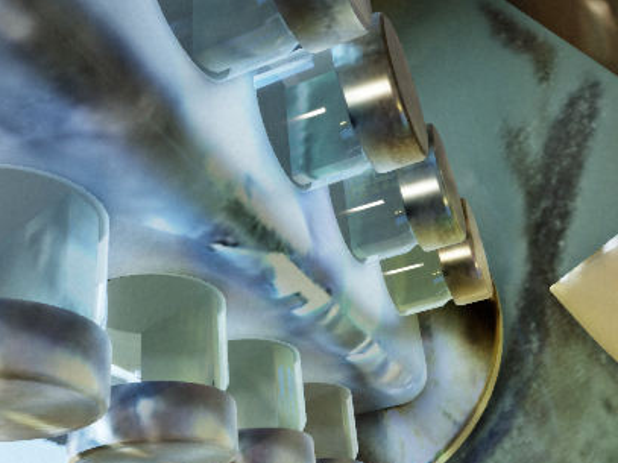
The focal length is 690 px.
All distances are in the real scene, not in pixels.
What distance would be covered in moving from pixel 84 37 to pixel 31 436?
9.1 centimetres

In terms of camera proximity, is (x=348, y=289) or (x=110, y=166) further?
(x=348, y=289)

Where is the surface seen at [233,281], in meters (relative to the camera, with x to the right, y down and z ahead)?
(-0.023, 0.015, 0.209)

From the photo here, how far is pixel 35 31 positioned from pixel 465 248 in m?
0.199

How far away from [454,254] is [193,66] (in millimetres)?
153

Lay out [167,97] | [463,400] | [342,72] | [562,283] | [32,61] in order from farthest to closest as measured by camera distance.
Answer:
[463,400]
[562,283]
[342,72]
[167,97]
[32,61]

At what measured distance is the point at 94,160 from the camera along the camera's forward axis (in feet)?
0.512

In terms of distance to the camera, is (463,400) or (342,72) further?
(463,400)

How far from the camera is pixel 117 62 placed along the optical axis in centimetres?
14.3

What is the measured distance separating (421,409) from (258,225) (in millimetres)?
175

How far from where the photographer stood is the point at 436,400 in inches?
12.93

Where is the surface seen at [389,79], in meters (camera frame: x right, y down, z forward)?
(0.022, -0.042, 0.195)

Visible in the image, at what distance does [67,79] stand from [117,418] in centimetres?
8.6

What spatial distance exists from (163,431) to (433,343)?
19.4 centimetres

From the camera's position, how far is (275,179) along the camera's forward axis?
0.676 feet

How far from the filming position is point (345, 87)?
0.653ft

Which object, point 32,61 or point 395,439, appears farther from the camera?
point 395,439

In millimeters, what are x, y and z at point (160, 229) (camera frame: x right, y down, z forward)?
(-38, 0, 182)

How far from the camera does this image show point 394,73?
196mm

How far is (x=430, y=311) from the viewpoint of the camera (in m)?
0.350

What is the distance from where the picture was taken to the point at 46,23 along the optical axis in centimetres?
12.9

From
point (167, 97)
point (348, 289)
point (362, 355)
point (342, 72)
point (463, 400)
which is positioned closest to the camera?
point (167, 97)

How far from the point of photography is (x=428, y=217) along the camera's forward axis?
0.245m
